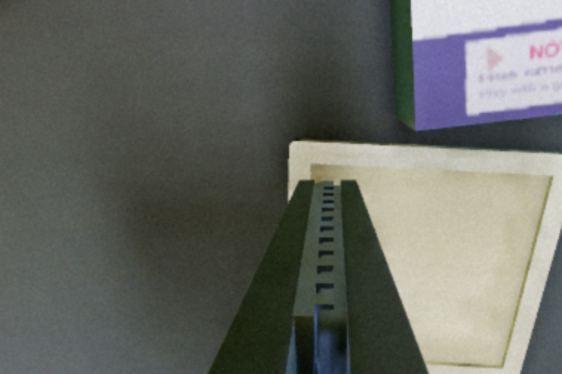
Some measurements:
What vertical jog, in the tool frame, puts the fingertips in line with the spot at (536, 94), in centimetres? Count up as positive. 2.7
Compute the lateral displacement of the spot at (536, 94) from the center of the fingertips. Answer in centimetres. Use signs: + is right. 5.6
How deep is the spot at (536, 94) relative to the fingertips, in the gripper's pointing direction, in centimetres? 3.4
